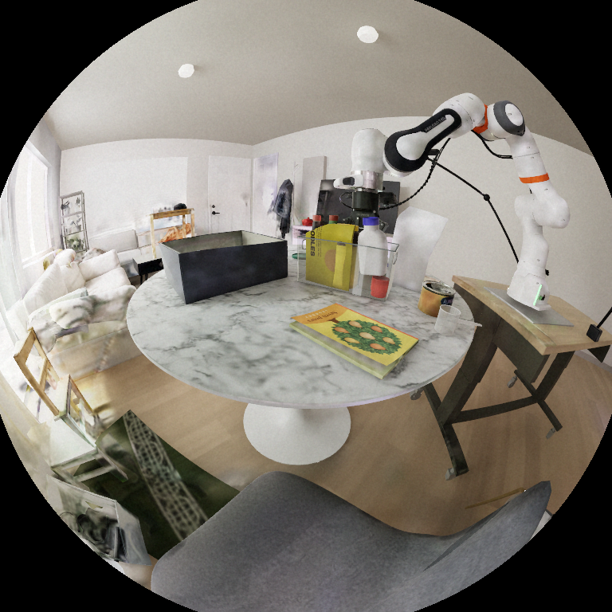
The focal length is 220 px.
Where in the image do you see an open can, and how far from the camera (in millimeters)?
(427, 301), 457 millimeters

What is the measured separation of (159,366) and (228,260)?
0.977 ft

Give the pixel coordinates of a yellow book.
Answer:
[355, 334]

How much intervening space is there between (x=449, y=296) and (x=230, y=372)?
1.510 feet

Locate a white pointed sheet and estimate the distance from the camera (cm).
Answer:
(416,244), 56.3 cm

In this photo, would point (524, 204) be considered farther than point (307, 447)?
No

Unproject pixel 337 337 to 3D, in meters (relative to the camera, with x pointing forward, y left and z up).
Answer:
(0.337, -0.048, -0.048)

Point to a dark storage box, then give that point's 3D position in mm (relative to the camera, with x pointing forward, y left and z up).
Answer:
[219,269], at (485, 199, 84)

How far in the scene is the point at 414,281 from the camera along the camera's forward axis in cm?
59.9

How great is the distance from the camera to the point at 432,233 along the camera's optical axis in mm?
523

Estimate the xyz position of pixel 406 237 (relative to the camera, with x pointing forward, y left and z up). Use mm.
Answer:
(578, -287, 195)

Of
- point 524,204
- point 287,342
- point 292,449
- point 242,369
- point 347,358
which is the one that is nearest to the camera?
point 242,369

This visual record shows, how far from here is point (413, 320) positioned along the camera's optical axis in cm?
43.5

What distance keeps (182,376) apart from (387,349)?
297 millimetres

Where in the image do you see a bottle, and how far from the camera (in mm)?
(378, 240), 472 mm

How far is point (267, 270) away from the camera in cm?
58.8

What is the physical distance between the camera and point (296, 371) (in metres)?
0.289

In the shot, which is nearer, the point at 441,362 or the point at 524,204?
the point at 441,362

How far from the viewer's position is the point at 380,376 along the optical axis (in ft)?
0.904

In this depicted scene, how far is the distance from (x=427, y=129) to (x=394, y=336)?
1.542 ft

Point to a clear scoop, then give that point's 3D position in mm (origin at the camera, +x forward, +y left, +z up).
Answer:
(447, 324), at (371, -272, -36)

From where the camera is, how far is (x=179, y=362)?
0.281 metres

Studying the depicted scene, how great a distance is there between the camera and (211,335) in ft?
1.163
